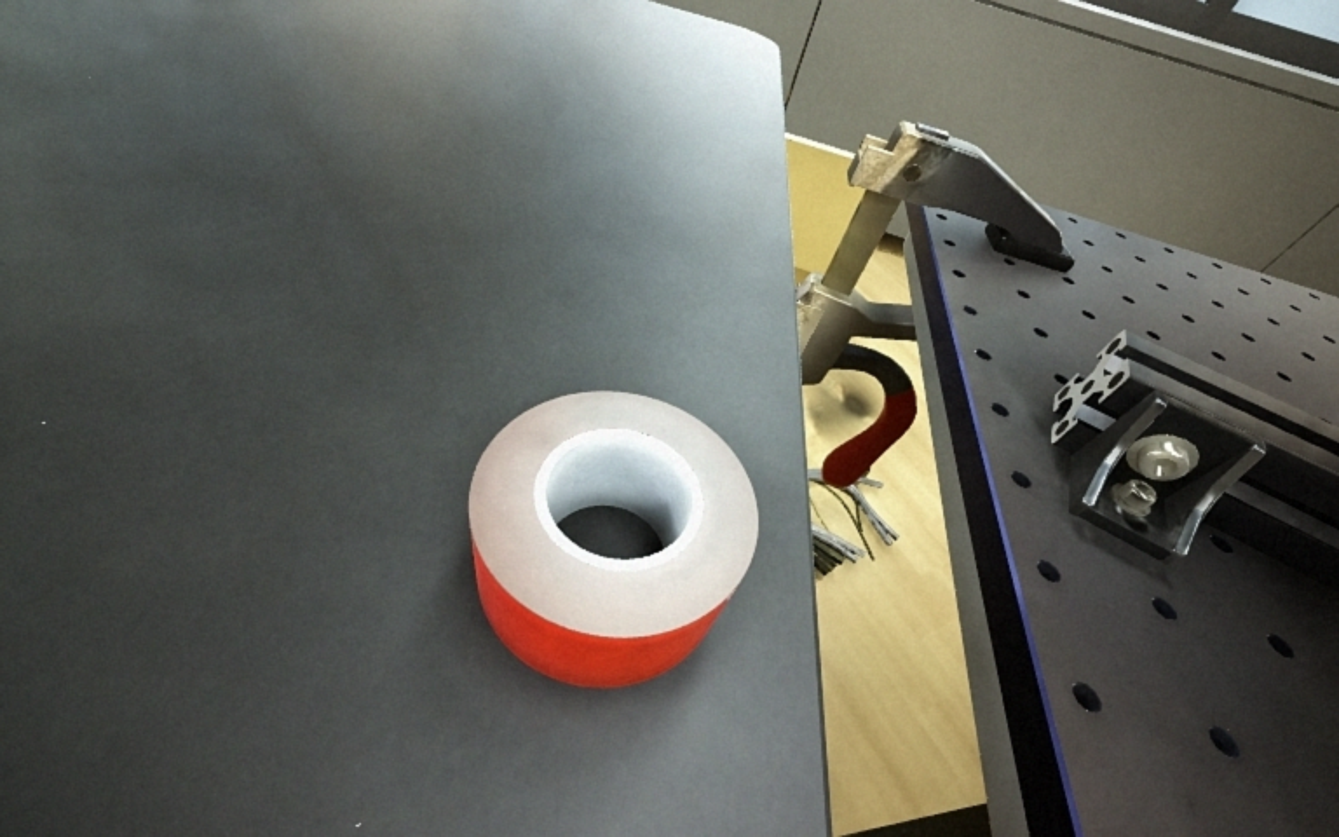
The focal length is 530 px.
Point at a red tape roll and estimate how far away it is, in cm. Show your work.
Position in the image: (537, 480)
Edge pixels: (613, 392), (613, 686)
Size in the image = 686 - 392 = 294 px
Actual size ≈ 5.5 cm
Distance from the camera = focal length * actual size / size in the image = 530 * 5.5 / 294 = 9.9 cm
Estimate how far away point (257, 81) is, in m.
0.232
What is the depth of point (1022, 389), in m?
0.185
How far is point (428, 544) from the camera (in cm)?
10.8
